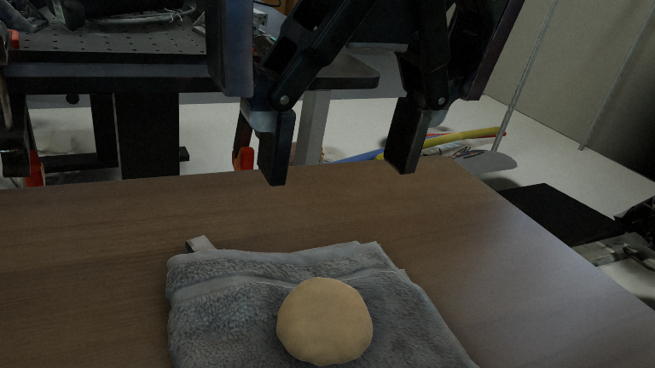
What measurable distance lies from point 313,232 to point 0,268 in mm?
227

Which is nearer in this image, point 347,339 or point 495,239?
point 347,339

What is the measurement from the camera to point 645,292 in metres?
1.56

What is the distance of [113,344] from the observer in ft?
0.85

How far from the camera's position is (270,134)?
19.3 cm

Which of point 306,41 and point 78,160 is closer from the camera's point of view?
point 306,41

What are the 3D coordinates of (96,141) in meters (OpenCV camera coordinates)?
(-0.814, -0.149, 1.535)

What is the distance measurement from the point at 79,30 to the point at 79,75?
0.12 metres

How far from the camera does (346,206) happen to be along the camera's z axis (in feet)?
1.41

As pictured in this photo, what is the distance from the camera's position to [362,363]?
0.848ft

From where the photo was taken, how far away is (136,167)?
58.2 cm

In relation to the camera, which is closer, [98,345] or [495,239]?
[98,345]

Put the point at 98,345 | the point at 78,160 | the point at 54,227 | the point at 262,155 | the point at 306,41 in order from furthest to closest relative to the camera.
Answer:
the point at 78,160
the point at 54,227
the point at 98,345
the point at 262,155
the point at 306,41

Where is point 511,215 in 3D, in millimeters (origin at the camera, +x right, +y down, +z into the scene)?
(199, 35, 471)

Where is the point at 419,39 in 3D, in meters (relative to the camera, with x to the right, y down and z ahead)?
(0.041, -0.064, 0.194)

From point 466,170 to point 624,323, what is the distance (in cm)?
24.4

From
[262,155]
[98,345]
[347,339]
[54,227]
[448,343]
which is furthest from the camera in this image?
[54,227]

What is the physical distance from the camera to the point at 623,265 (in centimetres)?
169.0

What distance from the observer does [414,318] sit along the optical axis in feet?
0.95

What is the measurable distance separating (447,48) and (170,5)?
1.674 ft

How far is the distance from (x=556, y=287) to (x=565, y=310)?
2.7 cm

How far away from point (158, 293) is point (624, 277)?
1.83m

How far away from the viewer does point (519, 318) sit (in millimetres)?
337
